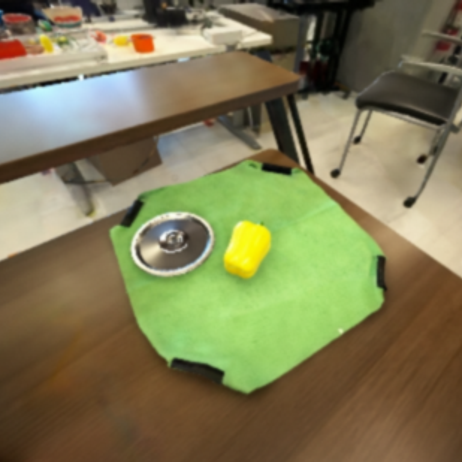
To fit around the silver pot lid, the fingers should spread ten centimetres.
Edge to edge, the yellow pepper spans four centimetres.
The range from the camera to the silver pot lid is thirty-one centimetres.
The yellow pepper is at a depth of twenty-seven centimetres.
